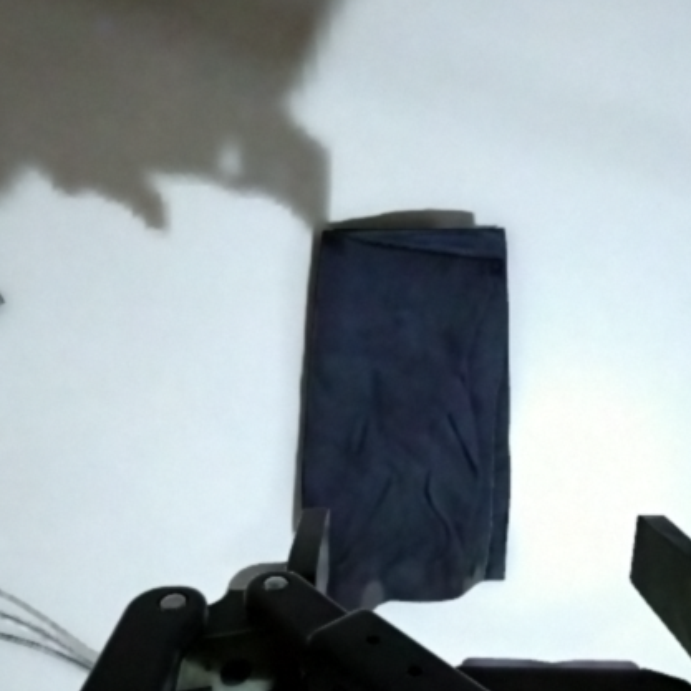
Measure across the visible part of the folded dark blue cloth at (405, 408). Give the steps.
True size ≈ 24.3 cm
Edge pixels: (405, 229), (405, 601)
Size in pixels = 601 - 229 = 372 px
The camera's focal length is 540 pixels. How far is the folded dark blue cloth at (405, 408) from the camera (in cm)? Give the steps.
Depth = focal length × true size / size in pixels = 540 × 24.3 / 372 = 35.3 cm
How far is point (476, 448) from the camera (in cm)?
35.8
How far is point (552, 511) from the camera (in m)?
0.409
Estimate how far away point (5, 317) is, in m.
0.371
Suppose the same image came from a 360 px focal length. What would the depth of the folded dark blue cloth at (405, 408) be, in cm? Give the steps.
Depth = focal length × true size / size in pixels = 360 × 24.3 / 372 = 23.5 cm
